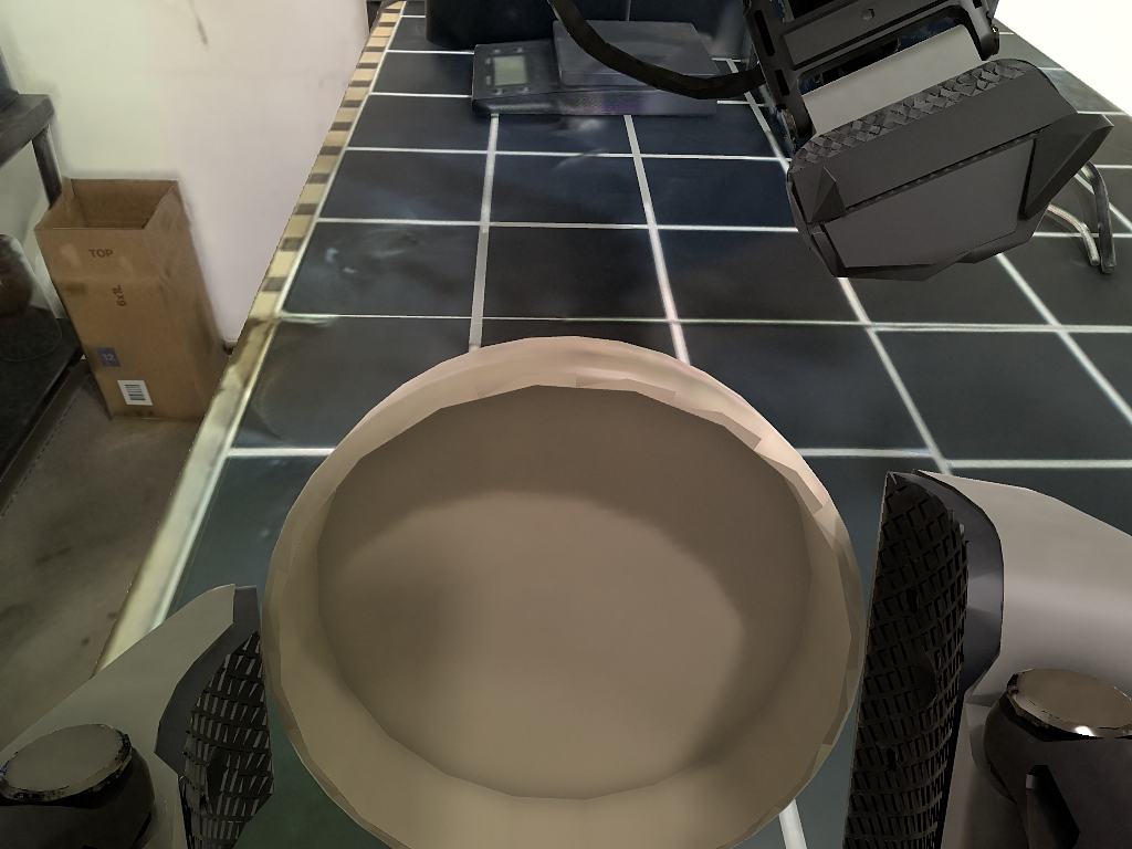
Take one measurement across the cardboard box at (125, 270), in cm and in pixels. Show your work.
Physical span ≈ 49.0 cm
Edge pixels: (98, 178), (170, 417)
Apparent span = √((170 - 98)² + (417 - 178)²) = 250 px
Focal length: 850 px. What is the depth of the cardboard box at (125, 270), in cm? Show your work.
Distance = focal length · physical span / apparent span = 850 · 49.0 / 250 = 166.6 cm
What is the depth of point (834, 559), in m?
0.097
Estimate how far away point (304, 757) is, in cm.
10.2
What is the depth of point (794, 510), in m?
0.110
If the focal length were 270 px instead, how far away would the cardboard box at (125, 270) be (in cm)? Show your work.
Distance = focal length · physical span / apparent span = 270 · 49.0 / 250 = 52.9 cm
